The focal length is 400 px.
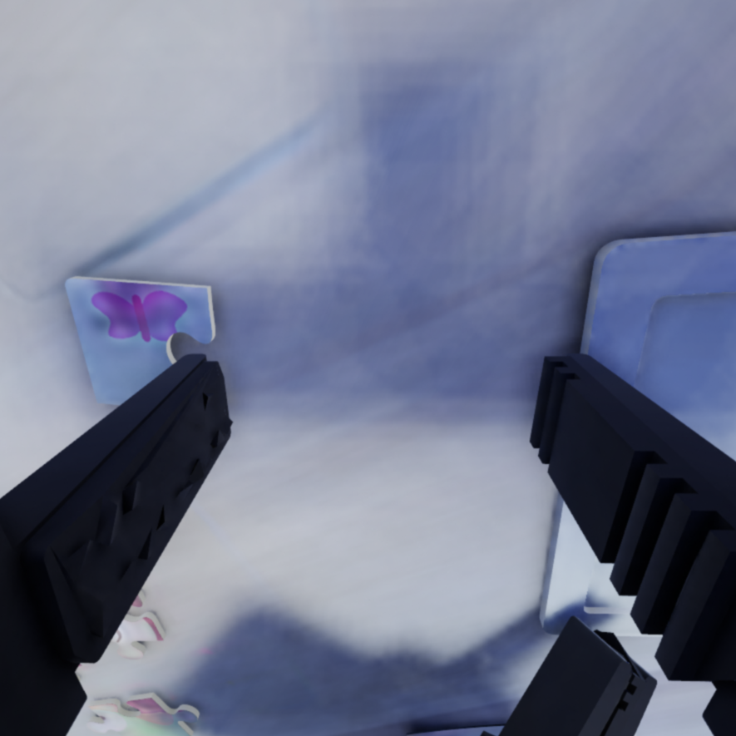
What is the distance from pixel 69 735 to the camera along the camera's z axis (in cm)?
17.6

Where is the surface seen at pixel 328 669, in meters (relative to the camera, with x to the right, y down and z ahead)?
(-0.013, 0.104, 0.141)

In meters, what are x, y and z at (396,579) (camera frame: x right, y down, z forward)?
(0.008, 0.061, 0.117)

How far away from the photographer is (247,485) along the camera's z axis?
10.5 centimetres

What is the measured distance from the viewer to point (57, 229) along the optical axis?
7.8 cm

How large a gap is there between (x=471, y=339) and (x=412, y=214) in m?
0.028

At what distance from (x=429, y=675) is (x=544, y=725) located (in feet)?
0.164

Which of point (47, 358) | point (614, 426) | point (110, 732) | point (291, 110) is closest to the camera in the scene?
point (614, 426)

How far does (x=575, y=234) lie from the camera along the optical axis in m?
0.072

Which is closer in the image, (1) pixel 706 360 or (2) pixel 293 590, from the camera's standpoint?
(1) pixel 706 360

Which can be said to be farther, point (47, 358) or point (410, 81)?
point (47, 358)

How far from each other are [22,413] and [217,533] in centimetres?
5.7

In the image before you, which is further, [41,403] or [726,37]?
[41,403]

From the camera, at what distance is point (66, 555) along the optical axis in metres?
0.034

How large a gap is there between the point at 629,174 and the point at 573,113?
1.4 cm

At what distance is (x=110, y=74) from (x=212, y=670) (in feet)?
0.580

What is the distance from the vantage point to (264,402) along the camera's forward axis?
0.093 m

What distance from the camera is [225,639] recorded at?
13.7cm

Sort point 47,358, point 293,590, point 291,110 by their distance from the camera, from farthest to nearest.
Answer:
point 293,590, point 47,358, point 291,110

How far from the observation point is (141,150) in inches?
2.76

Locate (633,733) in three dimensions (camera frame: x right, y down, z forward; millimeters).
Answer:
(61, 84, 94)

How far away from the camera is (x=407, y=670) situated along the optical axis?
0.453 ft

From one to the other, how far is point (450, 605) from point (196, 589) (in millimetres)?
78
